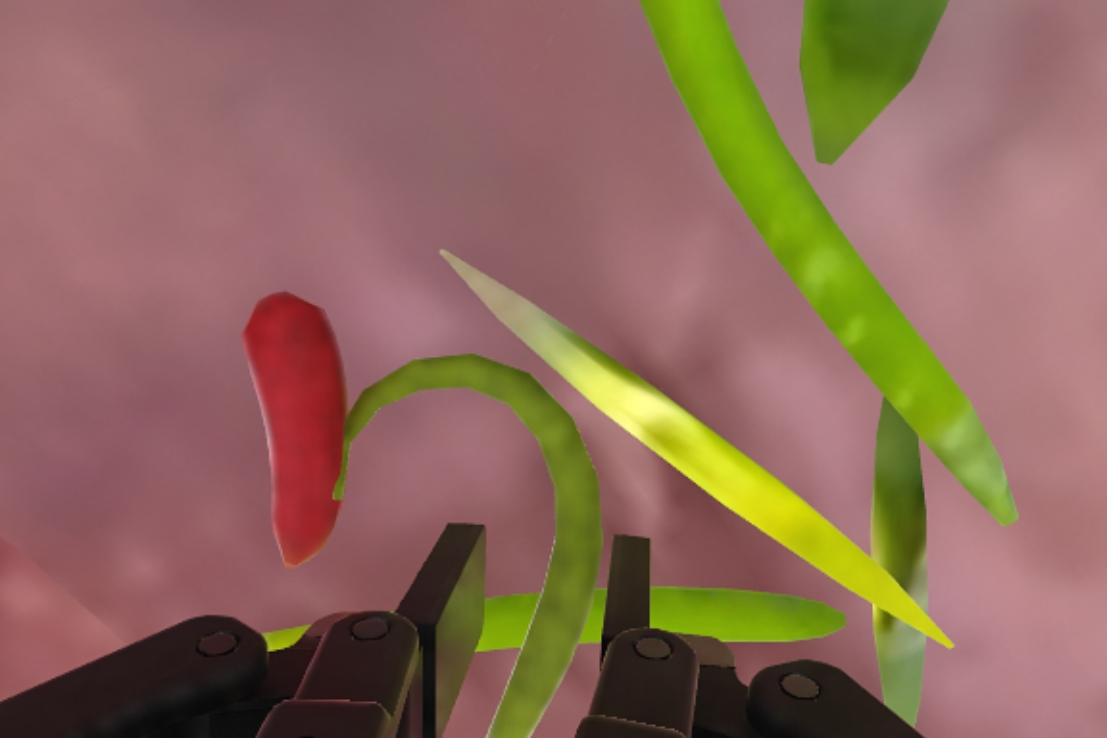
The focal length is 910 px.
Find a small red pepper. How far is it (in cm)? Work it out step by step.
Location: (296, 444)
Endpoints: (282, 292), (324, 545)
Span in pixels = sqrt((324 - 282)^2 + (545 - 292)^2) = 256 px
True span ≈ 5.5 cm
Distance = focal length * true span / span in pixels = 910 * 5.5 / 256 = 19.6 cm
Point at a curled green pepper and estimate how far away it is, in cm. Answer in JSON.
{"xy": [556, 627], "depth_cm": 18.7}
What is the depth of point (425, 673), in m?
0.130
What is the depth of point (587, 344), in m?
0.183
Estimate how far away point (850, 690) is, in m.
0.111
